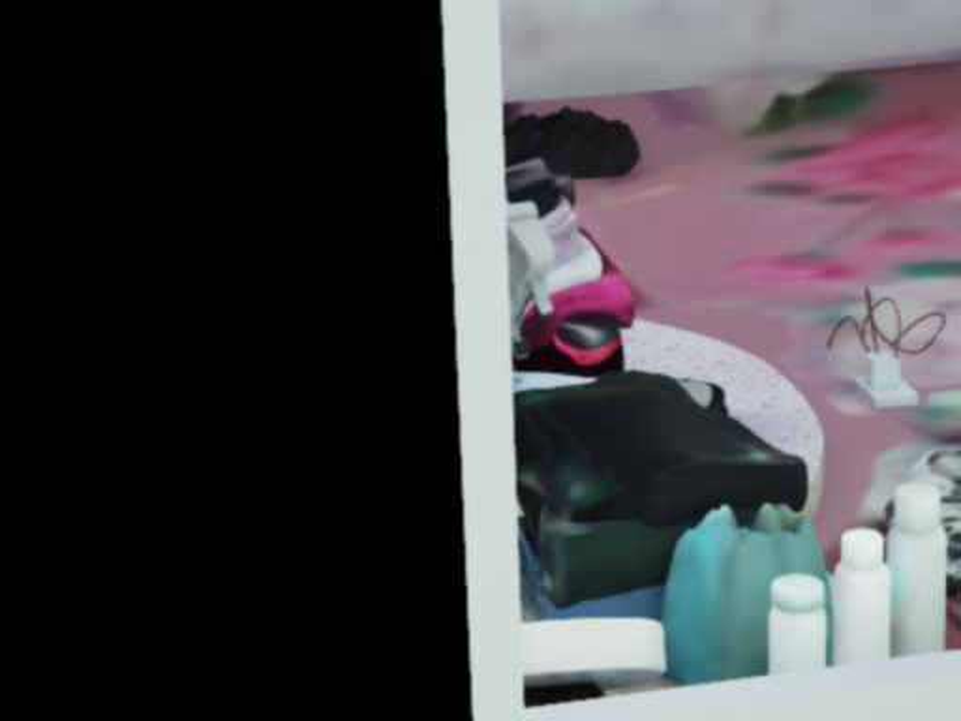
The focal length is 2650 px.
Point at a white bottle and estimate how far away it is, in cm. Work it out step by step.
Location: (860, 592)
Endpoints: (833, 598), (889, 598)
Span in pixels = 889 - 833 = 56 px
Actual span ≈ 5.8 cm
Distance = focal length · actual span / span in pixels = 2650 · 5.8 / 56 = 274.5 cm
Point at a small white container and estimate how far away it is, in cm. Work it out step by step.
Location: (806, 633)
Endpoints: (769, 624), (825, 624)
Span in pixels = 825 - 769 = 56 px
Actual span ≈ 5.8 cm
Distance = focal length · actual span / span in pixels = 2650 · 5.8 / 56 = 274.5 cm
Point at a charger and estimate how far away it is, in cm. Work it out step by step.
Location: (881, 372)
Endpoints: (881, 351), (886, 407)
Span in pixels = √((886 - 881)² + (407 - 351)²) = 56 px
Actual span ≈ 9.0 cm
Distance = focal length · actual span / span in pixels = 2650 · 9.0 / 56 = 425.9 cm
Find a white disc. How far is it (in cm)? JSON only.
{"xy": [633, 639], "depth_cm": 273.6}
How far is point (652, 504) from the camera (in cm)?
297.8
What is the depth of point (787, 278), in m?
4.668
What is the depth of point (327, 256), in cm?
221.4
